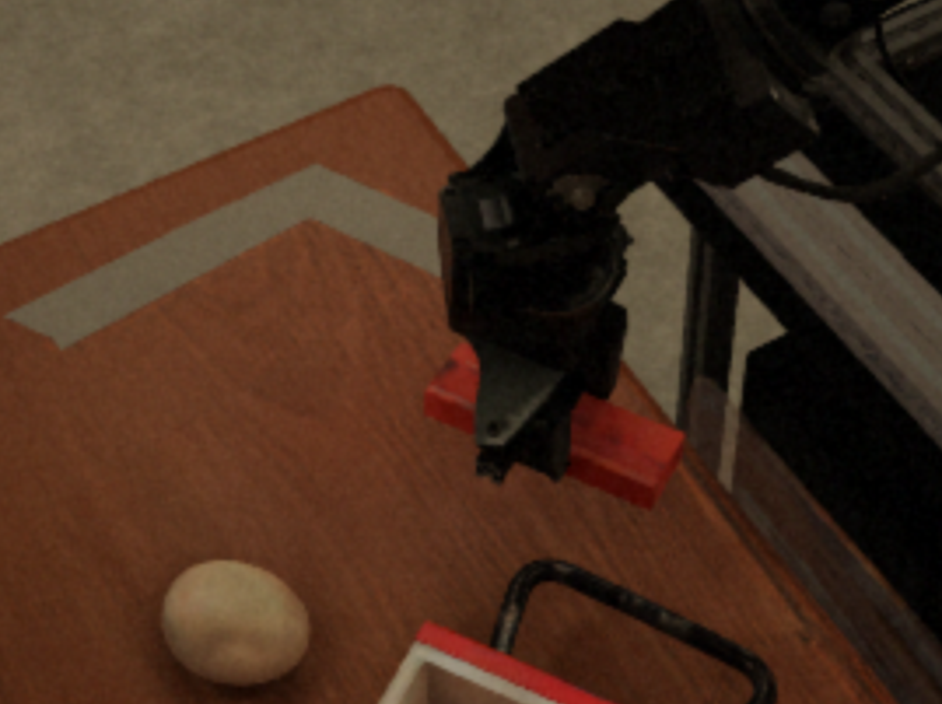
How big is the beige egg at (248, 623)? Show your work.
Physical size ≈ 5.3 cm
Endpoints: (161, 623), (307, 623)
Apparent size = 307 − 161 = 146 px
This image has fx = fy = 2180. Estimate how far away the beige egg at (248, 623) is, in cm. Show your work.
Distance = focal length × physical size ÷ apparent size = 2180 × 5.3 ÷ 146 = 79.1 cm
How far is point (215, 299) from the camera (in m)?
0.920
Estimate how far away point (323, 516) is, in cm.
84.4
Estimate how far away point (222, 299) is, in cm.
92.0
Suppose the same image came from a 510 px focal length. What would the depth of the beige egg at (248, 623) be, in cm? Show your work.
Distance = focal length × physical size ÷ apparent size = 510 × 5.3 ÷ 146 = 18.5 cm
